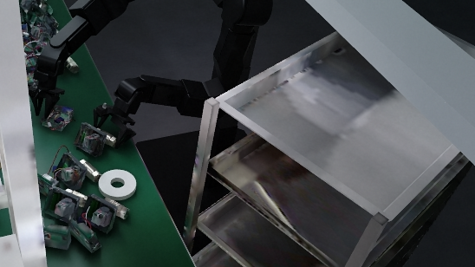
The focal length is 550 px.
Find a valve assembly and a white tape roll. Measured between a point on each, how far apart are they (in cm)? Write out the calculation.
Valve assembly: at (95, 209), depth ~ 154.3 cm
White tape roll: at (119, 194), depth ~ 162.9 cm
Gap across the image ~ 6.5 cm
Depth gap = 162.9 - 154.3 = 8.6 cm
Total distance = sqrt(gap across the image**2 + depth gap**2) = sqrt(6.5**2 + 8.6**2) = 10.8 cm
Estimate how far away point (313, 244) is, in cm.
132.2
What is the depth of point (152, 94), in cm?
178.3
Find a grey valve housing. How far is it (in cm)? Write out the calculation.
Position in the image: (88, 138)
Edges: (88, 153), (100, 129)
Apparent span = sqrt((100 - 88)**2 + (153 - 129)**2) = 27 px
True span ~ 8.6 cm
Depth = focal length * true span / apparent span = 550 * 8.6 / 27 = 175.2 cm
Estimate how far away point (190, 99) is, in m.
1.795
